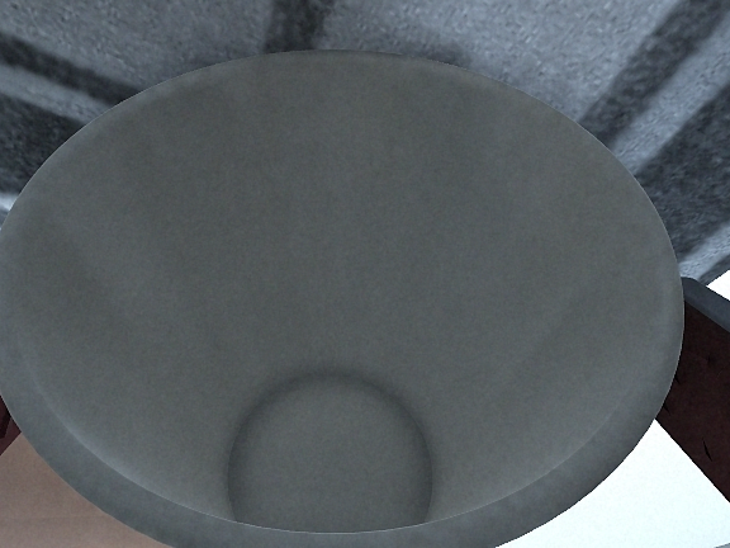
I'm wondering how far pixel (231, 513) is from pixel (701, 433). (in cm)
approx. 9.6 centimeters
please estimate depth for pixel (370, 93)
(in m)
approx. 0.085 meters
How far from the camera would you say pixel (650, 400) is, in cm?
approx. 4.4 centimeters
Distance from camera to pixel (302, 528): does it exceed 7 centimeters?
yep
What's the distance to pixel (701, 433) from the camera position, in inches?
approx. 2.5 inches
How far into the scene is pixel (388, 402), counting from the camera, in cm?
approx. 13.9 centimeters
